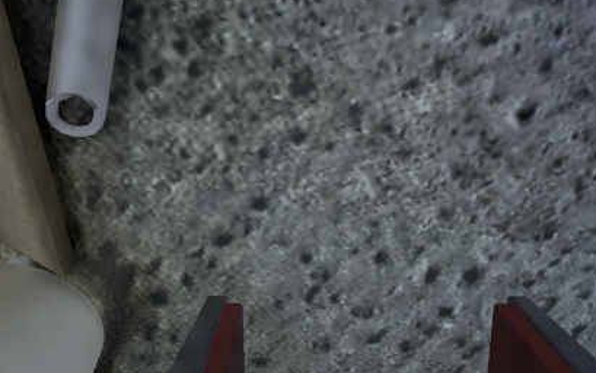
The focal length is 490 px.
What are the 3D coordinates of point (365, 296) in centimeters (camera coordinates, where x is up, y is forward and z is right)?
(-5.2, 23.4, 3.2)

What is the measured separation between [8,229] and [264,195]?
98mm

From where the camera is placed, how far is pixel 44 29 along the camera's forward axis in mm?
172

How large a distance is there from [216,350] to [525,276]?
0.203m

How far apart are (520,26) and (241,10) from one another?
10.4cm

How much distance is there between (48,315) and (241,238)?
0.082m

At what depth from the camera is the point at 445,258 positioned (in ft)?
0.748

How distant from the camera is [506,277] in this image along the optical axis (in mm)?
235

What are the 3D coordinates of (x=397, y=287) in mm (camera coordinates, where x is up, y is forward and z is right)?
(-48, 233, 47)

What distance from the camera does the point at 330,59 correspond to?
18.4cm

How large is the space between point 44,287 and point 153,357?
64 millimetres

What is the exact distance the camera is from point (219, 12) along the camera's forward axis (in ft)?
0.570

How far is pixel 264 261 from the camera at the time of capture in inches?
8.72

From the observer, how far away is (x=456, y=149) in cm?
20.4

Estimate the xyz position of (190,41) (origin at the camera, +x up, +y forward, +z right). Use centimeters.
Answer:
(5.2, 17.7, -3.9)

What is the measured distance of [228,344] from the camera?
75mm

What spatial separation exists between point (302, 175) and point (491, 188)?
83 millimetres

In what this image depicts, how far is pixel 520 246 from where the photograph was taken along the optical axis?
22.8 centimetres
